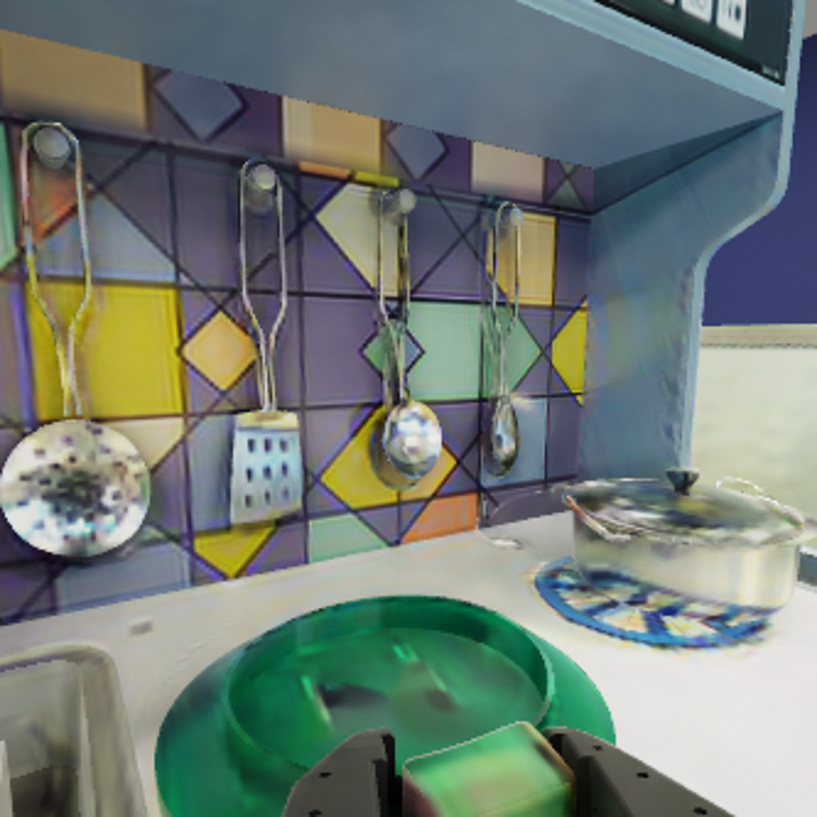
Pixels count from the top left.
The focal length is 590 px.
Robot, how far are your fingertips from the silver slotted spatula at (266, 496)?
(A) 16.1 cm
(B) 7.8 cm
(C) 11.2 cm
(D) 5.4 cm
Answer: (A) 16.1 cm
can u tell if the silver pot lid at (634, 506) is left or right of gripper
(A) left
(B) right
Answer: (B) right
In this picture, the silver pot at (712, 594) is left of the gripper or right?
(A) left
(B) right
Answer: (B) right
